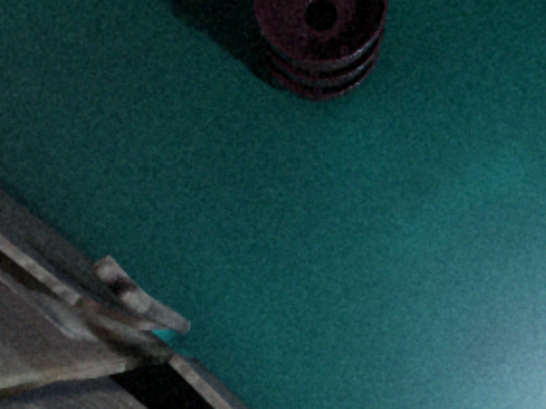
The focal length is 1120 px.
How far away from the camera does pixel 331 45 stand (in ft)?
1.67

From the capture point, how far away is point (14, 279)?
1.351 ft

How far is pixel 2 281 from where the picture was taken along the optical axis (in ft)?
1.29

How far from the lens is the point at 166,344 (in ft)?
1.82

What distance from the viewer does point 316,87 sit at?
0.54 m

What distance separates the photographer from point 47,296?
43.0cm

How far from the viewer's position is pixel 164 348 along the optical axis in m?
0.54

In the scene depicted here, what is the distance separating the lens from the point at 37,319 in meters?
0.38
